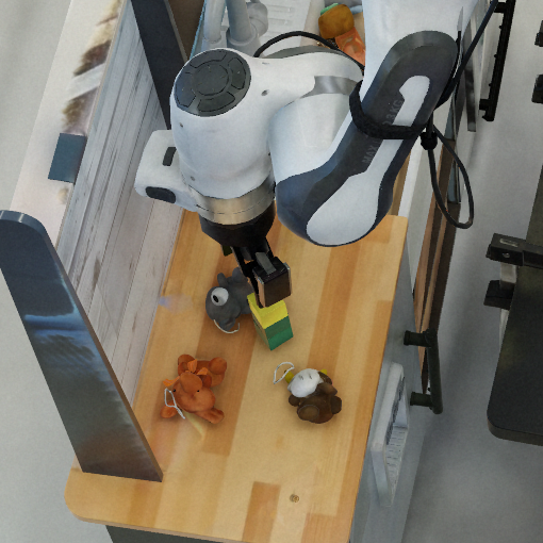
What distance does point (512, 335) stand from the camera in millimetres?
2113

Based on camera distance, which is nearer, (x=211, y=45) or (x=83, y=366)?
(x=83, y=366)

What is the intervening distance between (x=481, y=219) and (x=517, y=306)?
0.875 meters

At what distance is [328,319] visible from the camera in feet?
7.542

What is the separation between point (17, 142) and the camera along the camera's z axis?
3142 millimetres

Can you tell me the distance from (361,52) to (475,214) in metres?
0.536

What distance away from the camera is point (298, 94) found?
6.222 feet

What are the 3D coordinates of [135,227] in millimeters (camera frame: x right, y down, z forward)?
(-137, -45, 2197)

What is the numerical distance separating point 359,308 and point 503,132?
2.716ft

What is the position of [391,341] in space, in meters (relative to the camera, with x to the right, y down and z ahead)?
(0.131, 0.076, 2.367)

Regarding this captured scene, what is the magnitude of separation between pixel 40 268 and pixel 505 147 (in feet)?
4.331

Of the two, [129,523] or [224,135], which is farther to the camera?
[129,523]

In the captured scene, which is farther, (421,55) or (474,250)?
(474,250)

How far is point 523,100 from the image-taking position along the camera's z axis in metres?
3.083

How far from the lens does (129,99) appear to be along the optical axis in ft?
6.937

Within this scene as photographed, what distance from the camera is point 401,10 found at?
68.52 inches

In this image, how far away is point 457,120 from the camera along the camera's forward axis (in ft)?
9.335
